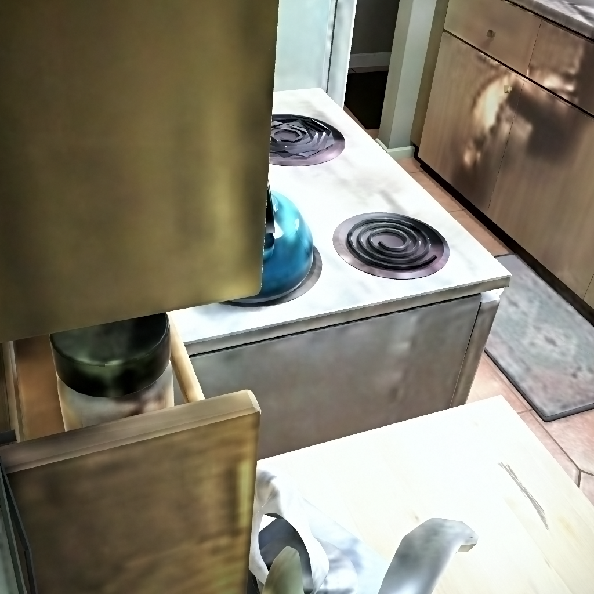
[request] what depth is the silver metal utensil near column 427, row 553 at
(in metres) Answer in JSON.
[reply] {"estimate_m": 0.394}
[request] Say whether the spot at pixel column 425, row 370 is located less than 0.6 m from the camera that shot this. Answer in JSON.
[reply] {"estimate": false}
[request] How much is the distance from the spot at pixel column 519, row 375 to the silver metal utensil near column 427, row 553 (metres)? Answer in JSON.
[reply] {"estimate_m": 1.940}
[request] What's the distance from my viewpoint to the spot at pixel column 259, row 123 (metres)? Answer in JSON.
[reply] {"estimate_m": 0.181}
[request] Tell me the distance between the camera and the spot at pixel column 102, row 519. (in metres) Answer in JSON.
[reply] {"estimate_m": 0.262}
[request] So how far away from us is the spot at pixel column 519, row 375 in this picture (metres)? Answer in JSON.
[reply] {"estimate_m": 2.219}
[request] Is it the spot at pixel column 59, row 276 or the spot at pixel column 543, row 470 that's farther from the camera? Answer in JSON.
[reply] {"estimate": "spot at pixel column 543, row 470"}
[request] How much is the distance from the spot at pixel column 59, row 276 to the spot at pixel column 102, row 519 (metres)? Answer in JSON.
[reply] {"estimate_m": 0.118}
